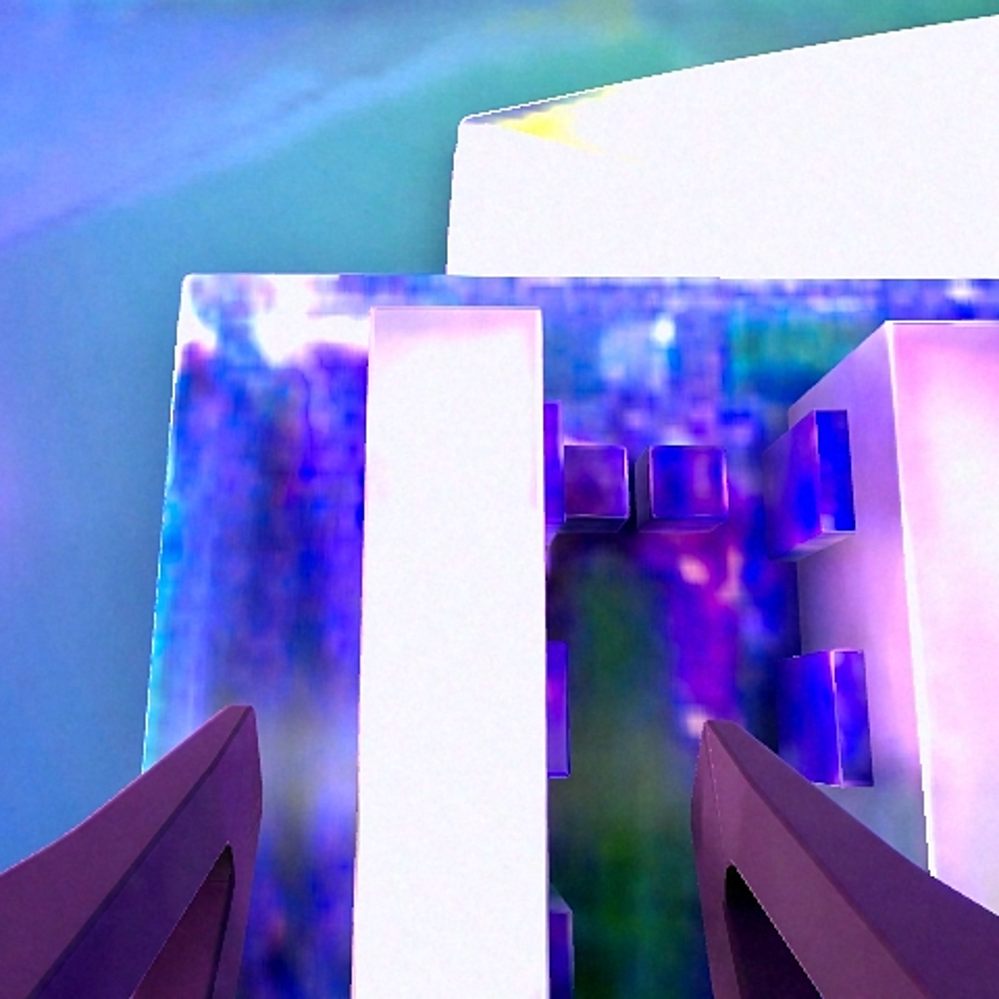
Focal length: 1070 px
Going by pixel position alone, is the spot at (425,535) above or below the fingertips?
above
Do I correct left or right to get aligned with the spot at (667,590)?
right
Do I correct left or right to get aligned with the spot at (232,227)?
left
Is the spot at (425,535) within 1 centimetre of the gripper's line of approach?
no
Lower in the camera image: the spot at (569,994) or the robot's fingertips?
the spot at (569,994)
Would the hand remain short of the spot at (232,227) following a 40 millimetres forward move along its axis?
yes
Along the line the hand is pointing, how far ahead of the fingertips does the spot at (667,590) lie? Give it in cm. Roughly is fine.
approx. 3 centimetres
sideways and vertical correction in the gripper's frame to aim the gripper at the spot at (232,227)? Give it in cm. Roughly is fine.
left 4 centimetres, up 3 centimetres
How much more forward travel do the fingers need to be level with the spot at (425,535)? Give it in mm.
approx. 8 millimetres
